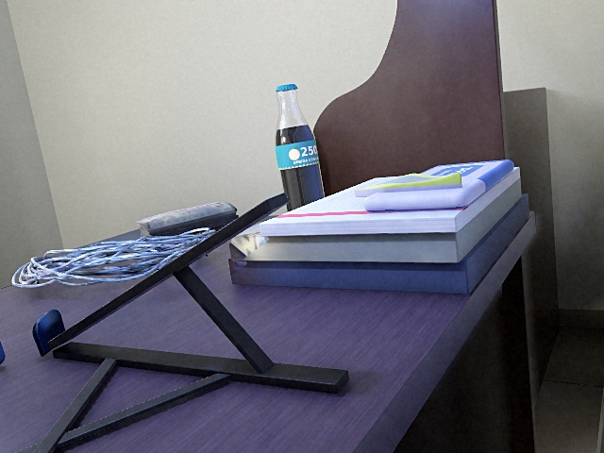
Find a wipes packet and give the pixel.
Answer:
(434, 200)

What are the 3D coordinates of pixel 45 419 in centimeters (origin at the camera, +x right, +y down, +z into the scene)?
(-14.3, 10.8, 30.1)

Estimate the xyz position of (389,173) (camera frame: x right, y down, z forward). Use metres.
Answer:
(0.115, -0.070, 0.707)

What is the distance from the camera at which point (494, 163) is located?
1.760ft

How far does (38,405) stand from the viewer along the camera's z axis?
320 mm

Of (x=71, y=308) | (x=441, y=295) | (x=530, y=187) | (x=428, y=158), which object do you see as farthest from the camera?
(x=530, y=187)

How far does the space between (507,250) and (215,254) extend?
0.339 m

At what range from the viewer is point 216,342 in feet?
1.239

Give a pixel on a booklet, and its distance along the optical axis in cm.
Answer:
[350, 209], 47.4 cm

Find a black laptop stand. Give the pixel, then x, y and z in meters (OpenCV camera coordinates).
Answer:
(47, 334), at (-0.186, 0.079, 0.392)

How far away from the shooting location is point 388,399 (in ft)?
0.882

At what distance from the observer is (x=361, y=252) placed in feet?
1.409

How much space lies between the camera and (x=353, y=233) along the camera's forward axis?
0.425 meters

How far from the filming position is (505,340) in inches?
26.13

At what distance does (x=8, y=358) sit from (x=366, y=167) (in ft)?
1.563

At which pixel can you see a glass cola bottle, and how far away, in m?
[294, 170], 0.697 m

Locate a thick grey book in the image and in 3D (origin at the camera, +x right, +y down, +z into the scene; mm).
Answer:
(427, 243), at (93, 13, 399)

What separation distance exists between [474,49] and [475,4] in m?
0.049

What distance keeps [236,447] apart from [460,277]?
0.219m

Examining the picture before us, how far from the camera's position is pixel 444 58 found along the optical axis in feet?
2.093

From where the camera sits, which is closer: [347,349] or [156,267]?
[347,349]

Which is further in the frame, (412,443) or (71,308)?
(71,308)
